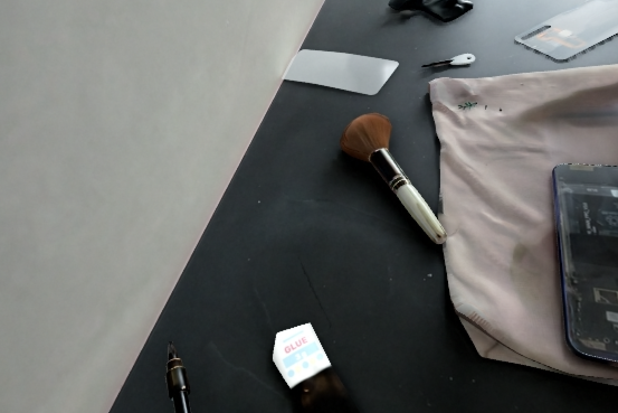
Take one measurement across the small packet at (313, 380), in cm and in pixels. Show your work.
Physical span ≈ 3.3 cm
Edges: (292, 391), (335, 370)
Apparent span = √((335 − 292)² + (391 − 370)²) = 48 px
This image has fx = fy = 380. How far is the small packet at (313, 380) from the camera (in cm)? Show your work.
Depth = focal length × physical span ÷ apparent span = 380 × 3.3 ÷ 48 = 26.1 cm
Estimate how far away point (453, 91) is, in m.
0.411
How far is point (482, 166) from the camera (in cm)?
34.8
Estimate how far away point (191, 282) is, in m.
0.362
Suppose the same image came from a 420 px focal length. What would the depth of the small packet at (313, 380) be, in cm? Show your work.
Depth = focal length × physical span ÷ apparent span = 420 × 3.3 ÷ 48 = 28.9 cm
